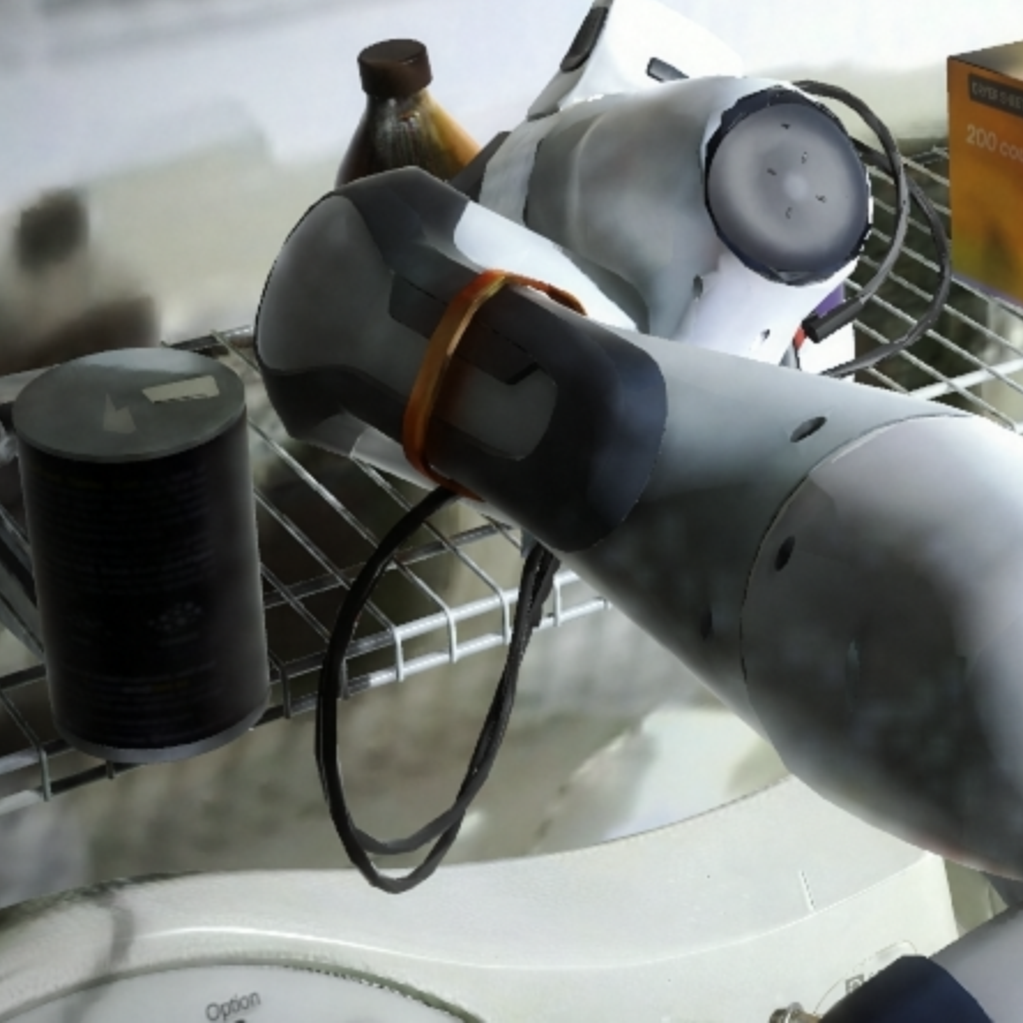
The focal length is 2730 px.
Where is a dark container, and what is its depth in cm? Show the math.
Position in the image: (160, 505)
Opposite edges: (124, 350), (161, 762)
Size in the image = sqrt((161 - 124)^2 + (762 - 350)^2) = 414 px
Actual size ≈ 15.9 cm
Depth = focal length * actual size / size in the image = 2730 * 15.9 / 414 = 104.8 cm
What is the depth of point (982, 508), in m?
0.671
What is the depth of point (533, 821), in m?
1.684
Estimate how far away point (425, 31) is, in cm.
141.7
